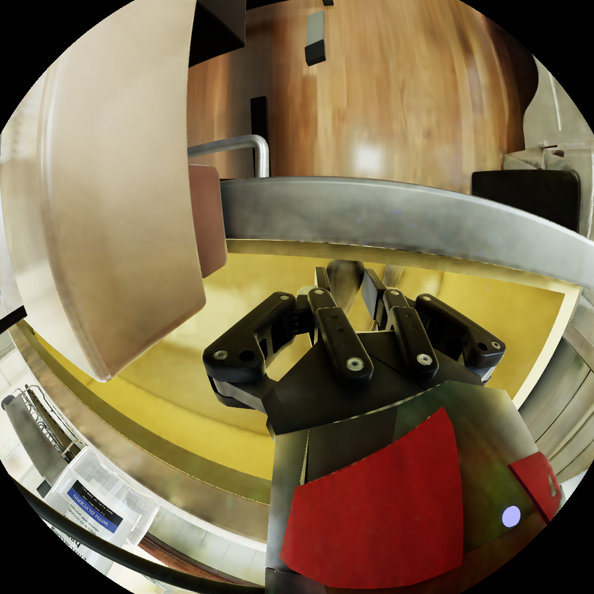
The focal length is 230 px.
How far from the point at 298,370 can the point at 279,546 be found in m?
0.06

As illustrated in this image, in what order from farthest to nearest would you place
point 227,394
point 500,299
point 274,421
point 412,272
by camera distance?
1. point 412,272
2. point 500,299
3. point 227,394
4. point 274,421

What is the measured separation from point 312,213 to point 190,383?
1.440 feet

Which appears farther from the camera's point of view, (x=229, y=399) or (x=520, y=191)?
(x=520, y=191)

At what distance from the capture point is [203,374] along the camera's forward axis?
0.37 metres

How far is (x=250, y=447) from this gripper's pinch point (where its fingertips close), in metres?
0.39

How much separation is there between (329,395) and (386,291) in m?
0.08

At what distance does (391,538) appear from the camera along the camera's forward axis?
1.7 cm

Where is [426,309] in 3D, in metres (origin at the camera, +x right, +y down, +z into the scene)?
(0.068, 0.007, 0.111)

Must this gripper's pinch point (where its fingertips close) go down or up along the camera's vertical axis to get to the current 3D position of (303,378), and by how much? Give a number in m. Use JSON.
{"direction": "down", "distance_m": 0.040}

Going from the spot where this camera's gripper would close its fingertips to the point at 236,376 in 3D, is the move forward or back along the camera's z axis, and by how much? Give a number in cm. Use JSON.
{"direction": "back", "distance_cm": 9.0}

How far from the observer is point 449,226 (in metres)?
0.05

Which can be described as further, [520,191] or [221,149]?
[520,191]

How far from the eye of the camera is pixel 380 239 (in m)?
0.06

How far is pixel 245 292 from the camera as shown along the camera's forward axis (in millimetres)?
277

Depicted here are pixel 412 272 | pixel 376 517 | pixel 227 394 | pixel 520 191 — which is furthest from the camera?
pixel 520 191

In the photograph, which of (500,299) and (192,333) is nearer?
(500,299)

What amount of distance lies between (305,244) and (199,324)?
0.950 feet

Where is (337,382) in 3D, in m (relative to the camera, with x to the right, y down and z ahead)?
(0.013, 0.027, 0.071)

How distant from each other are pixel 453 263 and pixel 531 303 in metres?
0.07

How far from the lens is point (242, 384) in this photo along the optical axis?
3.07 inches

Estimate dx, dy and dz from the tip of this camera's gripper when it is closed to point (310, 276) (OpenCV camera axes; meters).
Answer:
(-0.020, -0.009, 0.082)

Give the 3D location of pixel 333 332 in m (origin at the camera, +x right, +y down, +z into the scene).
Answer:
(0.014, 0.013, 0.085)

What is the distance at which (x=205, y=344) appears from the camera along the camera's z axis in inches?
13.17

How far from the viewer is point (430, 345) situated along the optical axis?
0.08m

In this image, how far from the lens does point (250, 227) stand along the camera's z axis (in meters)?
0.06

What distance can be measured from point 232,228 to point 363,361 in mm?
57
